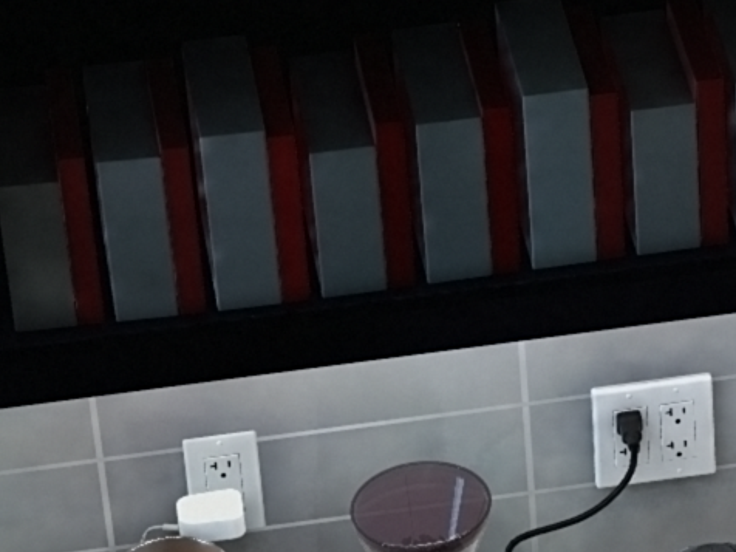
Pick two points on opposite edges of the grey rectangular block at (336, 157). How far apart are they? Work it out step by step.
Actual size ≈ 21.2 cm
Opposite edges: (326, 52), (350, 293)
Size in pixels = √((350 - 326)² + (293 - 52)²) = 242 px
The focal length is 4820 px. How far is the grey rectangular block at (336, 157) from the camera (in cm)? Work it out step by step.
Depth = focal length × actual size / size in pixels = 4820 × 21.2 / 242 = 422.2 cm
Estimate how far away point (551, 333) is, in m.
4.095
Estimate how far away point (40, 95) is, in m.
4.090
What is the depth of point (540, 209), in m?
4.061
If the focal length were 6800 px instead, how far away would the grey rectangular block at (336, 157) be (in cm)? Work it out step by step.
Depth = focal length × actual size / size in pixels = 6800 × 21.2 / 242 = 595.7 cm
